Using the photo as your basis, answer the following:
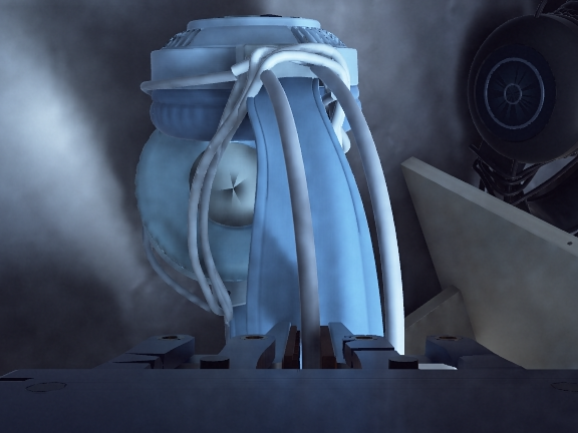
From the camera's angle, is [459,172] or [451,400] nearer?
[451,400]

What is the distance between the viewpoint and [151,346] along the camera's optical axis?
0.414 ft

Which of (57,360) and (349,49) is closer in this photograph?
(349,49)

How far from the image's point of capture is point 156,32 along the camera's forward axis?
0.37 m

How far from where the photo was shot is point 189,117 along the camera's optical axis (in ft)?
0.86

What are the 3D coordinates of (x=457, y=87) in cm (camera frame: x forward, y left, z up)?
(48.7, -13.4, 10.3)

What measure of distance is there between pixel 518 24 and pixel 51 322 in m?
0.38

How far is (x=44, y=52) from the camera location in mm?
350

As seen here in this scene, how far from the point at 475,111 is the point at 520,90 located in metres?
0.04

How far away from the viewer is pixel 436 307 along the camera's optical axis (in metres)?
0.52

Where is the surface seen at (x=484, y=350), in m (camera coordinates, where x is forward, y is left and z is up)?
(0.119, -0.038, -0.026)

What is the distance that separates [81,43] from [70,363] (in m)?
0.21

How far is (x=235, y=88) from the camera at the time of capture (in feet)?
0.79

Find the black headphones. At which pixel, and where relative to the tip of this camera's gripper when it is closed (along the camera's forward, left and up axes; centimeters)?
[522, 93], offset (23.5, -15.8, 13.1)

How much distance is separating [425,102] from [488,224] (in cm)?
11.8

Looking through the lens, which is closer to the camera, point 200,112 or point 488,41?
point 200,112

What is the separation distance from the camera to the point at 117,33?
36.3 cm

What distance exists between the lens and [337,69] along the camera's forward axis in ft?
0.76

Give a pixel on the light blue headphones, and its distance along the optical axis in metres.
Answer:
[272, 217], 0.212 metres
